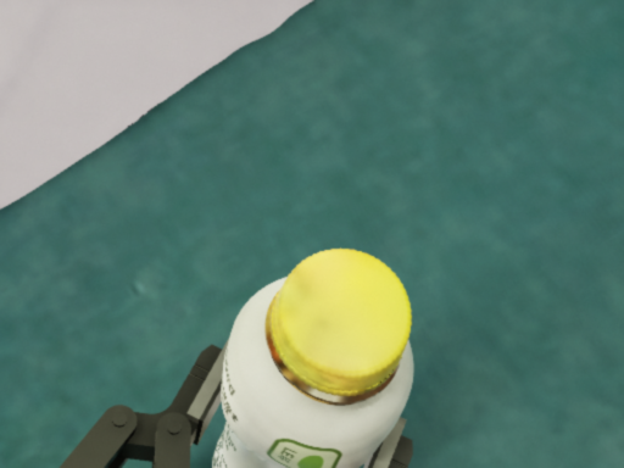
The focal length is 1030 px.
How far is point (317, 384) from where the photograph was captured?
0.298 meters

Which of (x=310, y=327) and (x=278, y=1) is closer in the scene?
(x=310, y=327)

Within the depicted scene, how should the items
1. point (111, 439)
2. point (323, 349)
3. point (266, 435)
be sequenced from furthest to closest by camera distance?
point (111, 439) → point (266, 435) → point (323, 349)

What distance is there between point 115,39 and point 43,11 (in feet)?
0.145

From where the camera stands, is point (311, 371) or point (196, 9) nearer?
point (311, 371)

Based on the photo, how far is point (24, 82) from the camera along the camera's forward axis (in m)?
0.570

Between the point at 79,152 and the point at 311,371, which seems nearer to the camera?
the point at 311,371

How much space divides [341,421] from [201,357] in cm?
8.5

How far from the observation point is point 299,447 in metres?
0.325

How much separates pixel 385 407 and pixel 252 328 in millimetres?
48

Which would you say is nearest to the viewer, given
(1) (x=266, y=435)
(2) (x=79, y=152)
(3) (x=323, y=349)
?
(3) (x=323, y=349)

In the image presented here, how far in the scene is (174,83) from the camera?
1.861 ft

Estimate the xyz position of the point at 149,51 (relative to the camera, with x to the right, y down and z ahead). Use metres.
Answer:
(-0.090, -0.101, 0.572)

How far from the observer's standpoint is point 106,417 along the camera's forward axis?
358mm

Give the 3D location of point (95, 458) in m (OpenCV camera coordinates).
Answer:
(-0.073, 0.076, 0.349)

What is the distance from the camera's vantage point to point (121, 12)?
0.578 meters

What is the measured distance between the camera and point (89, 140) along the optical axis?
22.06 inches

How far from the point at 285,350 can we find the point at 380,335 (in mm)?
28

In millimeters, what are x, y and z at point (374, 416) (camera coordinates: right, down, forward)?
(19, 56, 319)

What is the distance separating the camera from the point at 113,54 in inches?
22.52

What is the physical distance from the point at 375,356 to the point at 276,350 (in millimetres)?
33

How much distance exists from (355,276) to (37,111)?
32.4 cm

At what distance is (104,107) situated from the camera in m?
0.564
